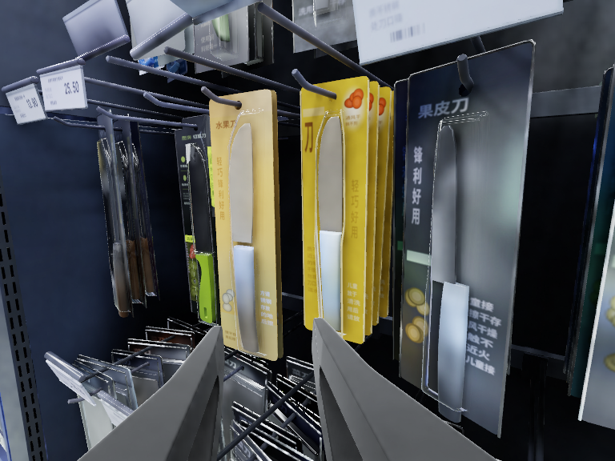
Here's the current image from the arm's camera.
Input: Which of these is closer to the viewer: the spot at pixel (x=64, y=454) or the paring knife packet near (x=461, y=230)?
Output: paring knife packet near (x=461, y=230)
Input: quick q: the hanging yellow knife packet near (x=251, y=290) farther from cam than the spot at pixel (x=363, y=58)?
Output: yes
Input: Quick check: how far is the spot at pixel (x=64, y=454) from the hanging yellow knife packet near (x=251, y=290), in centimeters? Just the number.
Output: 48.9
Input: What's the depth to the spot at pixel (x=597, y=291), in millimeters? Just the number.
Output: 282
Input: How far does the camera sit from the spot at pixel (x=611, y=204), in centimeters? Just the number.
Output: 26.9
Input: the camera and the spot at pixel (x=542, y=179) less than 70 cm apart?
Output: yes
